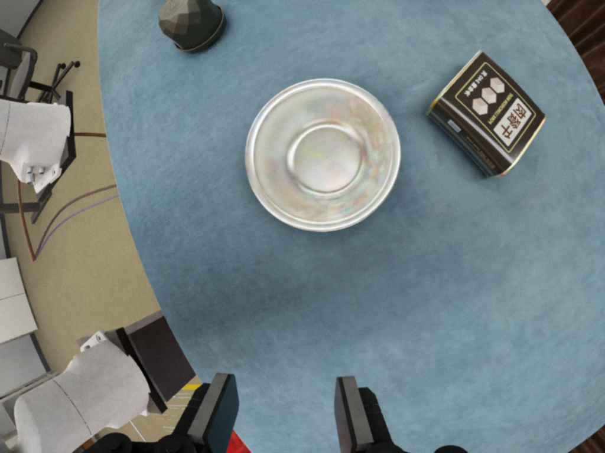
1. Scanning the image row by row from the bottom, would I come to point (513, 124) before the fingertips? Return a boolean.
False.
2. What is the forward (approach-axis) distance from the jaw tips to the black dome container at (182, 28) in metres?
Roughly 0.174 m.
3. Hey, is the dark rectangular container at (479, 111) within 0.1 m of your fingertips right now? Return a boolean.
False
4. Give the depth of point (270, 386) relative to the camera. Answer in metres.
Looks like 0.299 m.
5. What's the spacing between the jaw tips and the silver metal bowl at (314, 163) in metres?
Around 0.218 m to the silver metal bowl at (314, 163).
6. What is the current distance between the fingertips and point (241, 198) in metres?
roughly 0.228 m
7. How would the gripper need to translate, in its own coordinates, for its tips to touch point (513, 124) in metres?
Go 0.194 m to the right, 0.149 m up and 0.101 m forward.
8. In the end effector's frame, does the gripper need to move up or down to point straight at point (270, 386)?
For pointing at point (270, 386), the required vertical shift in the gripper frame is down.
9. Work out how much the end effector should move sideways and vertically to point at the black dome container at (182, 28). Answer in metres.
About 0.133 m to the left and 0.283 m up.
